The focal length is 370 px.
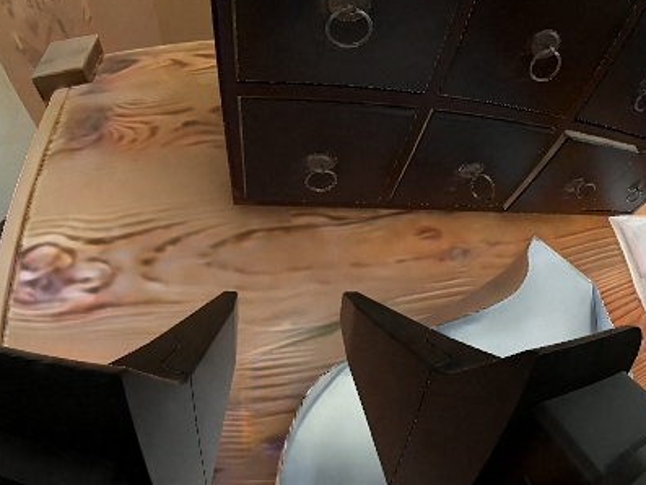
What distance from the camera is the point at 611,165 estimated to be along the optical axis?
21.1cm

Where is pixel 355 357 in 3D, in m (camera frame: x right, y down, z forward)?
(0.009, 0.030, 0.094)

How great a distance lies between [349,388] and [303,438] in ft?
0.126

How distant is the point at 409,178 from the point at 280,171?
8.1cm

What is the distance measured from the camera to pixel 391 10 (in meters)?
0.123

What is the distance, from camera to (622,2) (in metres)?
0.106

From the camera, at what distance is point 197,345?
2.51 inches

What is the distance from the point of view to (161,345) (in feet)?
0.202

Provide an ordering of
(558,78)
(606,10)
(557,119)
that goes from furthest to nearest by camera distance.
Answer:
1. (557,119)
2. (558,78)
3. (606,10)

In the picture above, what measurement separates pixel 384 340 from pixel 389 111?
5.10 inches

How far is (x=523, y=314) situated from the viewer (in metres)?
0.234

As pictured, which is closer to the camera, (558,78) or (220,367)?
(220,367)

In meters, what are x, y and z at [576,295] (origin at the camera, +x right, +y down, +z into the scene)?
(0.206, 0.046, 0.248)

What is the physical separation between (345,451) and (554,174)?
0.220m

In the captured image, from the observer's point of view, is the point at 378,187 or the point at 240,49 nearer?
the point at 240,49

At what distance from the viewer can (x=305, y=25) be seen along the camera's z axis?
127mm

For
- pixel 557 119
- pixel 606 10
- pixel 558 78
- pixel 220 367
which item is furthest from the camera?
pixel 557 119

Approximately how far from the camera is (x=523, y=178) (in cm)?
23.2

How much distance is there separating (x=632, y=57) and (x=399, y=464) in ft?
0.727

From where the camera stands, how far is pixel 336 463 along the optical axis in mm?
179

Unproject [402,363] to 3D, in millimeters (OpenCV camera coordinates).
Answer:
(16, 24, 70)

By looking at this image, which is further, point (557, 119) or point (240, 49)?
point (557, 119)

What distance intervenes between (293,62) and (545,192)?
208mm
